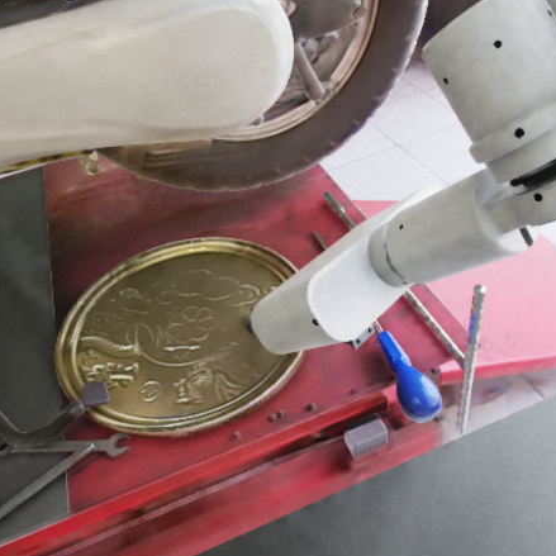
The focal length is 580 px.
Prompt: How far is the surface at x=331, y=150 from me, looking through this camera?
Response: approximately 69.3 cm

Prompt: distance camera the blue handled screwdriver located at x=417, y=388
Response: approximately 49.0 cm

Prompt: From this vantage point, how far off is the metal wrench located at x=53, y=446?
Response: approximately 52.1 cm

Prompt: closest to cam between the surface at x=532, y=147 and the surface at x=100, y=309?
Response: the surface at x=532, y=147

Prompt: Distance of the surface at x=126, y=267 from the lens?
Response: approximately 68.7 cm

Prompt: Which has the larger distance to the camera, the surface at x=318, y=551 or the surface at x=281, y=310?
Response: the surface at x=318, y=551

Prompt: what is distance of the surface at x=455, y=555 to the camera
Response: approximately 44.7 cm

